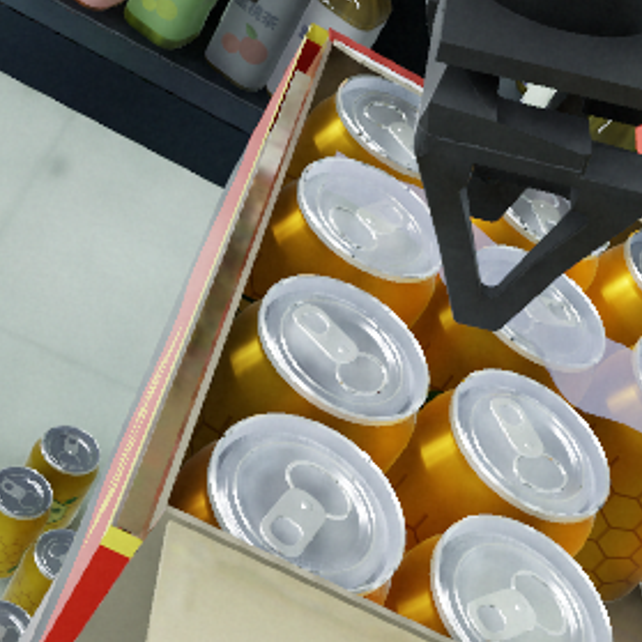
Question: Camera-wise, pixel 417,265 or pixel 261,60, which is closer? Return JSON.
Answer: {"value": "pixel 417,265"}

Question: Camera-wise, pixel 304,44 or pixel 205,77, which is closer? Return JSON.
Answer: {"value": "pixel 304,44"}

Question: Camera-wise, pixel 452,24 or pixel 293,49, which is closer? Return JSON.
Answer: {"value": "pixel 452,24"}

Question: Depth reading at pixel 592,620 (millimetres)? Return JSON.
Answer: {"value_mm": 399}

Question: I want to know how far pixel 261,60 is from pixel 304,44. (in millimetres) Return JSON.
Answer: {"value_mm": 1243}

